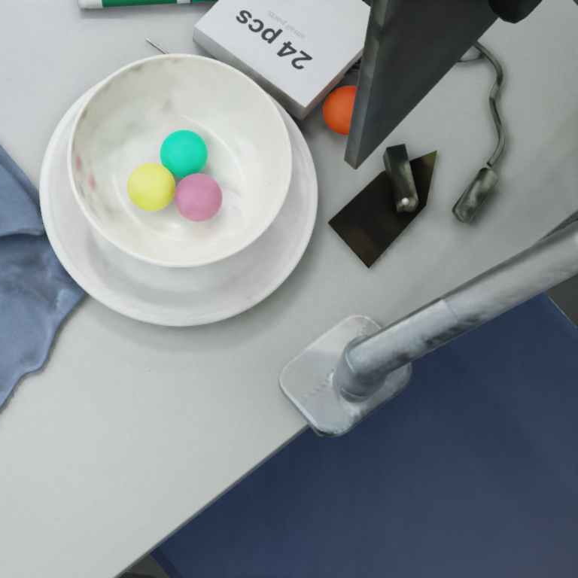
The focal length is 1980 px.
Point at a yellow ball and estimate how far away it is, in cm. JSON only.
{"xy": [146, 181], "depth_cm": 158.6}
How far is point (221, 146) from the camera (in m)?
1.634
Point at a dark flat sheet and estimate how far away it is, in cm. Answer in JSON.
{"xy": [359, 217], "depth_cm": 163.6}
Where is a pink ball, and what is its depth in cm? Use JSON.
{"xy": [193, 189], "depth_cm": 158.7}
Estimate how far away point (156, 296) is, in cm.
160.4
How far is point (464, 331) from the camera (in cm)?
147.7
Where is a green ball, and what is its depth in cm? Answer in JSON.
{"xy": [191, 156], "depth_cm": 159.7}
